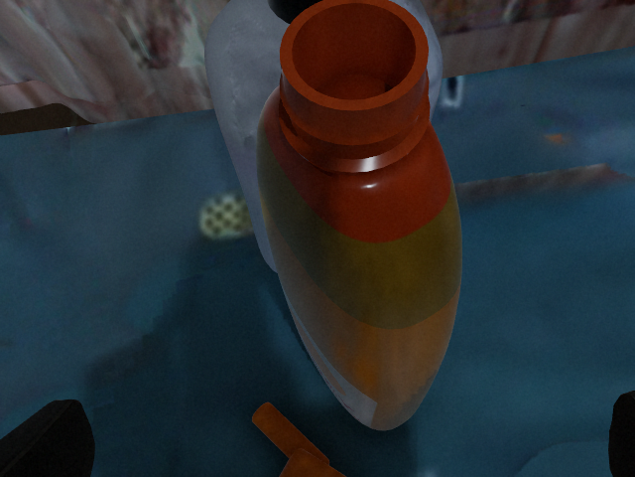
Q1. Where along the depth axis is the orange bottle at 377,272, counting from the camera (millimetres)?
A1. 114mm

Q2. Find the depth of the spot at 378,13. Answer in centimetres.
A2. 9.7cm

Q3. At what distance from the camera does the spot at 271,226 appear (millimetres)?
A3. 152mm

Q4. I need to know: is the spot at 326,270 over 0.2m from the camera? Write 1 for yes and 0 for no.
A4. 0

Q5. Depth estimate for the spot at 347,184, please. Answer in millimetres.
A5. 104mm

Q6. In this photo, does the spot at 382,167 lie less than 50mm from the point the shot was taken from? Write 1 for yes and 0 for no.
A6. 0

